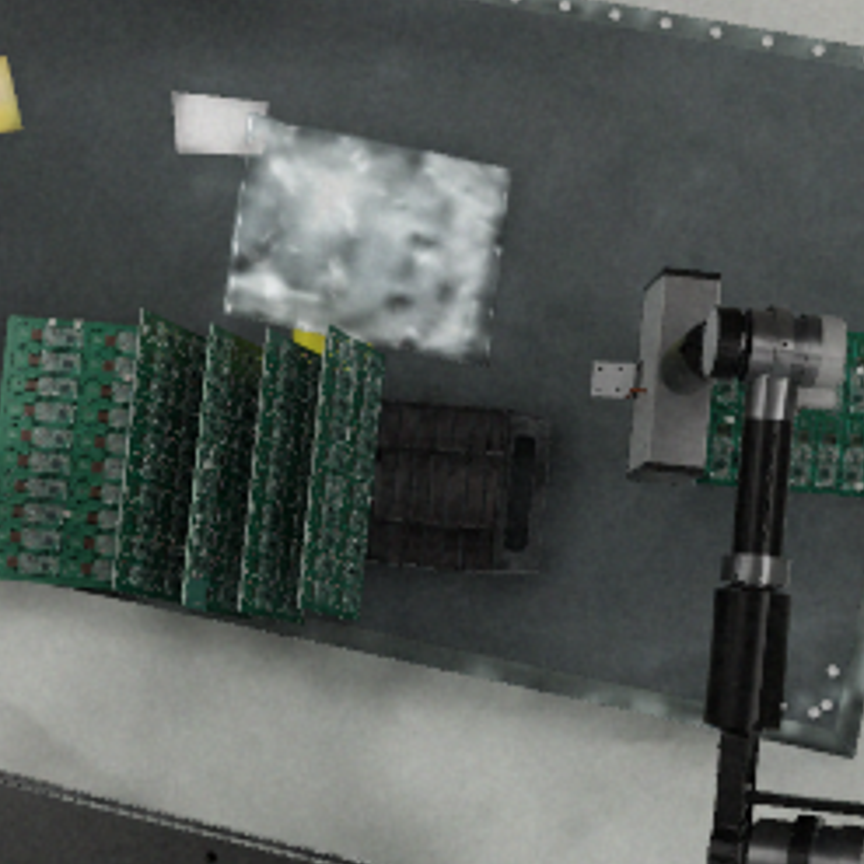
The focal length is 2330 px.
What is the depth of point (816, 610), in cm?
188.4
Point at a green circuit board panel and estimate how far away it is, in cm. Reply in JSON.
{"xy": [802, 452], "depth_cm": 189.1}
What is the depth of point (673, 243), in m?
1.919
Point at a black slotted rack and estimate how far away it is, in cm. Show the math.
Location: (494, 557)
Edges: (377, 481), (545, 496)
Apparent size = √((545 - 377)² + (496 - 481)²) = 169 px
Actual size ≈ 14.1 cm
Depth = focal length × actual size / apparent size = 2330 × 14.1 / 169 = 194.4 cm
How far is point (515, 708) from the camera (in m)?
2.072
